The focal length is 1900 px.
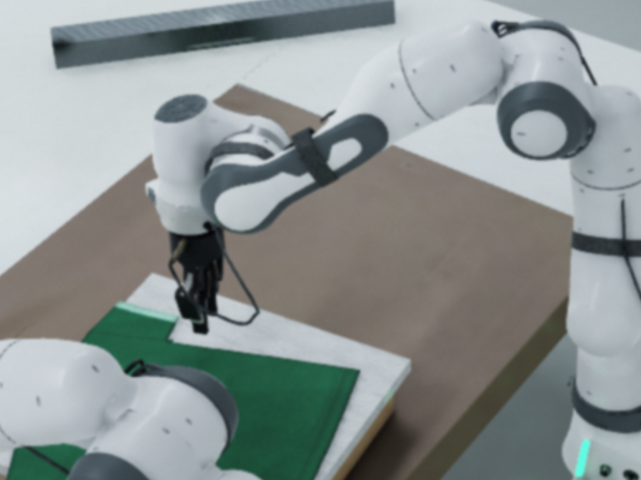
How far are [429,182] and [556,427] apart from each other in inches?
31.86

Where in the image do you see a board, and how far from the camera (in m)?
(295,343), 2.693 m

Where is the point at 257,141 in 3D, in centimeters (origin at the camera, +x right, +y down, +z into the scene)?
(-8.1, -12.6, 244.3)

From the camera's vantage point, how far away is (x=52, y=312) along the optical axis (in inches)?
114.54

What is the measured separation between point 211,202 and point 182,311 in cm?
24.6

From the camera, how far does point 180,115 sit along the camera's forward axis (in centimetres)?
244.3

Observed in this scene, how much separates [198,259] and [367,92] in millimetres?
368

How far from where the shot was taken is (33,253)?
3021mm

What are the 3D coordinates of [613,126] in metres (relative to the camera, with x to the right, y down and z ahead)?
(0.365, -0.142, 2.350)

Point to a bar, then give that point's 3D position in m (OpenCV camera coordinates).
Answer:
(180, 23), at (-0.252, -0.389, 3.420)

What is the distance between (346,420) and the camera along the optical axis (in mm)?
2571

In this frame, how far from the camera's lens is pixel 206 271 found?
2594 millimetres

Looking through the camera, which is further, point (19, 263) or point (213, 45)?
point (213, 45)

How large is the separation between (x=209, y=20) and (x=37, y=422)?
163.3 centimetres

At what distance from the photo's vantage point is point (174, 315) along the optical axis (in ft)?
9.007

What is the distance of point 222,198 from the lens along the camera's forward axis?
238.6cm

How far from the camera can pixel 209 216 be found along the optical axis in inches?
95.23

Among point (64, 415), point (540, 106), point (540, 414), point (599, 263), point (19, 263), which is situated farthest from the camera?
point (540, 414)

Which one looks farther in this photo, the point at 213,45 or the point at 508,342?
the point at 213,45
